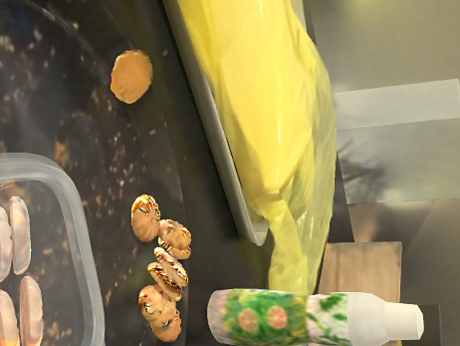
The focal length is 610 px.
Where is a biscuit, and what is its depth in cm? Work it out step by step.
Pixel: (175, 295)
Edges: (150, 264), (181, 297)
Size in pixels = √((181 − 150)² + (297 − 264)²) = 45 px
True size ≈ 3.7 cm
Depth = focal length × true size / size in pixels = 610 × 3.7 / 45 = 50.2 cm
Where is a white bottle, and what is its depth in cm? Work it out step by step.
Pixel: (340, 318)
Edges: (207, 317), (384, 320)
Size in pixels = √((384 − 207)² + (320 − 317)²) = 177 px
True size ≈ 17.1 cm
Depth = focal length × true size / size in pixels = 610 × 17.1 / 177 = 58.9 cm
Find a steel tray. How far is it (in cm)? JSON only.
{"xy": [220, 149], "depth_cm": 65.1}
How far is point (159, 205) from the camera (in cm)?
53.4
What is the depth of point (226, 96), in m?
0.615
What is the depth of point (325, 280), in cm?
111.7
